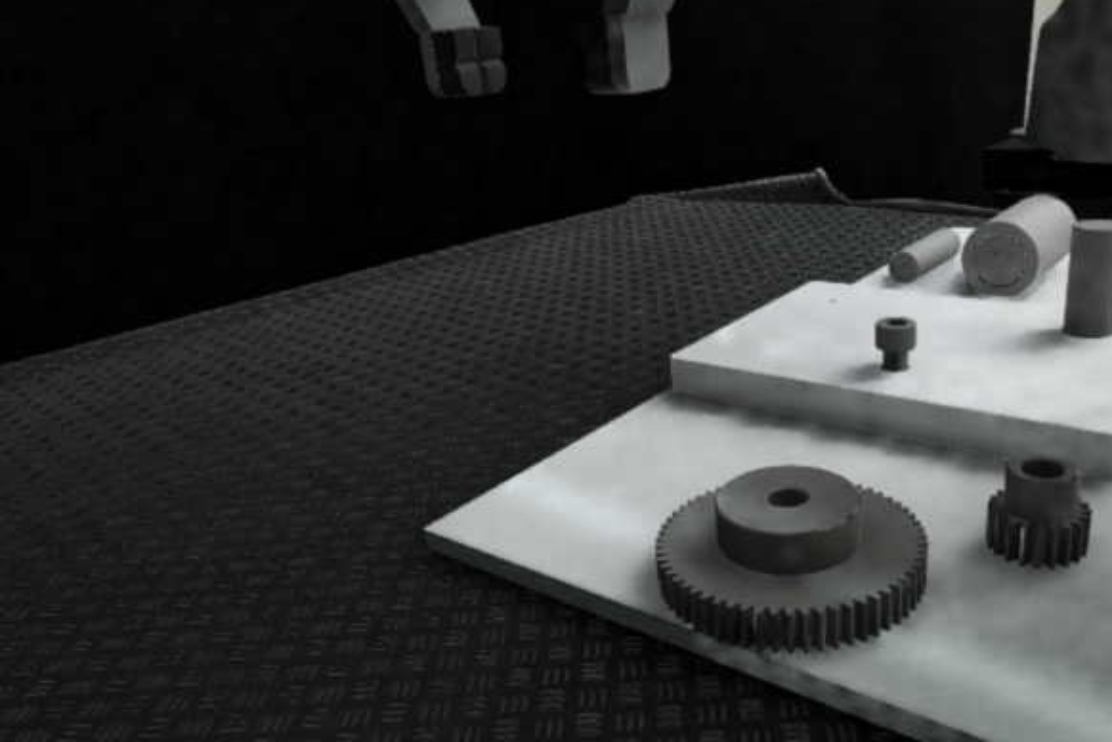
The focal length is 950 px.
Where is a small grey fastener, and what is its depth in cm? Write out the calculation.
Position in the image: (900, 331)
Edges: (896, 317), (896, 372)
Apparent size = 372 - 317 = 55 px
Real size ≈ 1.8 cm
Distance from the camera = focal length · real size / apparent size = 950 · 1.8 / 55 = 31.1 cm
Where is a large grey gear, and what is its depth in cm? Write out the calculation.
Position in the image: (822, 584)
Edges: (655, 559), (926, 559)
Apparent size = 926 - 655 = 271 px
Real size ≈ 6.0 cm
Distance from the camera = focal length · real size / apparent size = 950 · 6.0 / 271 = 21.0 cm
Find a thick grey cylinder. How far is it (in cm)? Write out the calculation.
Position in the image: (1046, 236)
Edges: (995, 216), (1042, 275)
Apparent size = √((1042 - 995)² + (275 - 216)²) = 75 px
Real size ≈ 3.2 cm
Distance from the camera = focal length · real size / apparent size = 950 · 3.2 / 75 = 40.5 cm
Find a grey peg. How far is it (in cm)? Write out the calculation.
Position in the image: (1097, 289)
Edges: (1088, 338), (1099, 220)
Apparent size = √((1099 - 1088)² + (338 - 220)²) = 119 px
Real size ≈ 3.8 cm
Distance from the camera = focal length · real size / apparent size = 950 · 3.8 / 119 = 30.3 cm
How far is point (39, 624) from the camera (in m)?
0.244
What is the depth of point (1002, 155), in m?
0.654
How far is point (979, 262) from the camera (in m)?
0.412
